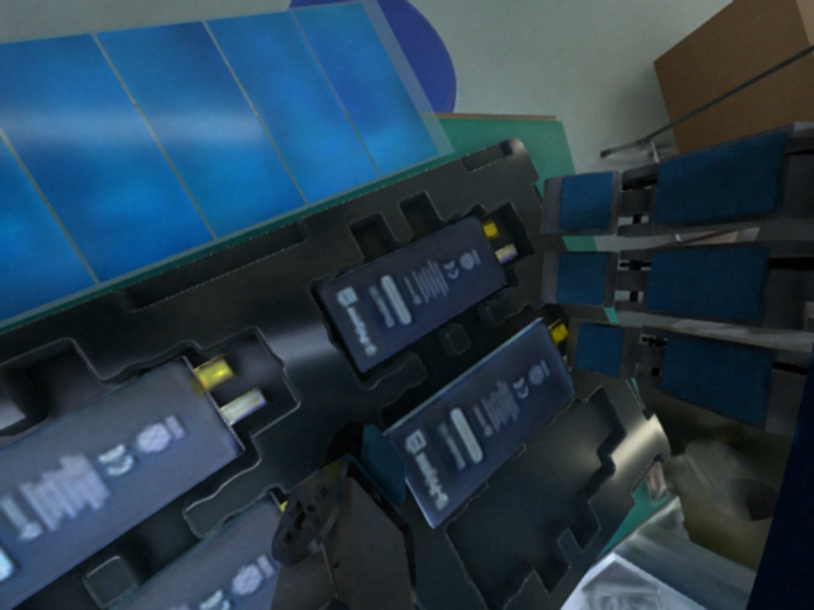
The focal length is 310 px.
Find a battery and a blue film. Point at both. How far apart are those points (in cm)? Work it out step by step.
Battery: pixel (475, 423), depth ≈ 13.4 cm
Blue film: pixel (96, 176), depth ≈ 12.4 cm
Difference across the image ≈ 18.4 cm
Depth difference = 13.4 - 12.4 = 1.0 cm
Straight-line distance = sqrt(difference across the image^2 + depth difference^2) = sqrt(18.4^2 + 1.0^2) = 18.4 cm
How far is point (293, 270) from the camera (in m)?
0.13
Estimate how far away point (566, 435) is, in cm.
18.4
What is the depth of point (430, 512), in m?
0.12
